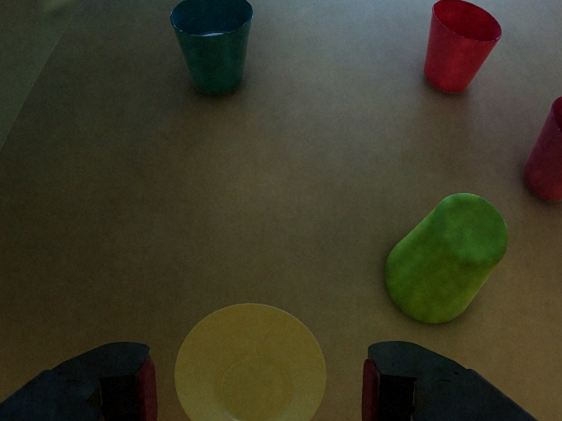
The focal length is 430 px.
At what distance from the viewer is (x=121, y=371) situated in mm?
157

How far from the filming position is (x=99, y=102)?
0.406m

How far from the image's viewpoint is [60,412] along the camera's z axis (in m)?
0.109

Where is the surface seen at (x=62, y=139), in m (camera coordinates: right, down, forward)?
(-0.215, -0.067, 0.379)

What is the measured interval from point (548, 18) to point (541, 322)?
0.505m

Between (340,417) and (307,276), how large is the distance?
0.353 ft

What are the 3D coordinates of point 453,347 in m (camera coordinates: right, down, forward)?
(0.129, 0.105, 0.294)

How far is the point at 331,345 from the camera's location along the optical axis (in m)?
0.295

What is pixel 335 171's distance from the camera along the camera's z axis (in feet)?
1.219

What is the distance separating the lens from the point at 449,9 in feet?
1.307

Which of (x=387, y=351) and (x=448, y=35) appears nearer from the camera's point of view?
(x=387, y=351)

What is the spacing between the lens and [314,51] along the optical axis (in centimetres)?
45.5

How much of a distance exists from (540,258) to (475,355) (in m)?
0.113

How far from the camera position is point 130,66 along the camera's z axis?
43.5 cm

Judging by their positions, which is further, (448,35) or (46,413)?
(448,35)

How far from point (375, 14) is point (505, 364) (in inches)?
17.01

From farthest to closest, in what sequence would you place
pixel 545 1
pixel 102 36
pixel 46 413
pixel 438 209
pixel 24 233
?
1. pixel 545 1
2. pixel 102 36
3. pixel 24 233
4. pixel 438 209
5. pixel 46 413
